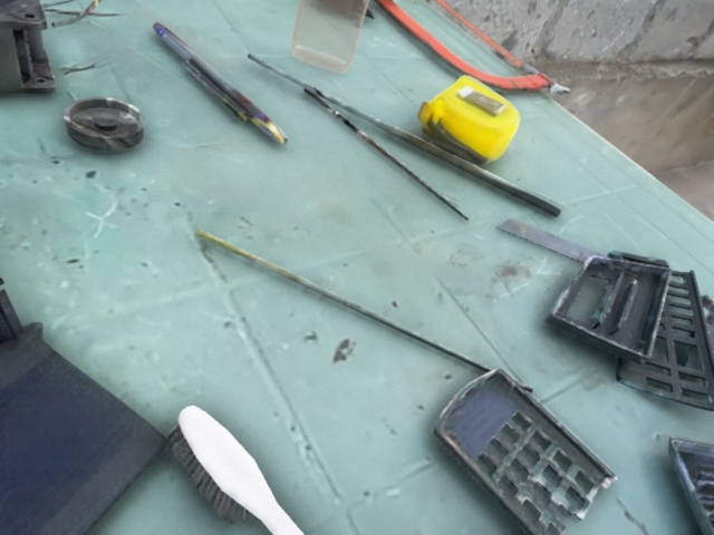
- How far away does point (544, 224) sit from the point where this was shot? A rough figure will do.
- 32 cm
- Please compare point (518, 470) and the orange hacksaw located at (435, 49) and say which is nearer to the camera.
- Point (518, 470)
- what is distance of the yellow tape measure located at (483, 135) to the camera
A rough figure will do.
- 33 cm
